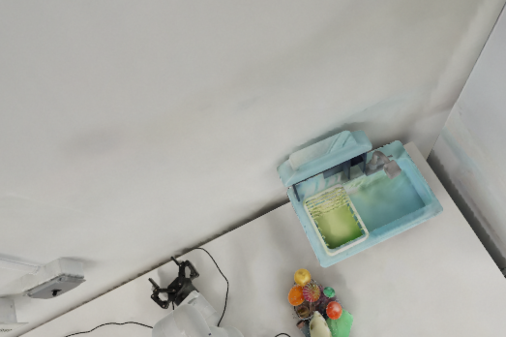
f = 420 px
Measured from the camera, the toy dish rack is 4 feet away.
